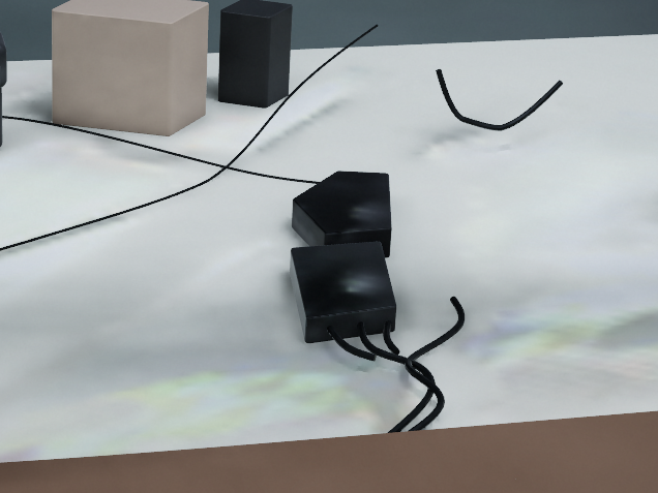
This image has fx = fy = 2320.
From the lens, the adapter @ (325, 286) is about 5.5 feet away.
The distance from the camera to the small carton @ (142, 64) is 6.4 feet.
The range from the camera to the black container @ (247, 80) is 6.6 feet.
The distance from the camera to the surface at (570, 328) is 5.6 feet.
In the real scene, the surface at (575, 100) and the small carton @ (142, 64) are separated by 1.3 feet, point to point.
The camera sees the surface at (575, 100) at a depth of 6.8 feet.
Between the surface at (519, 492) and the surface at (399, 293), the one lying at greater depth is the surface at (399, 293).
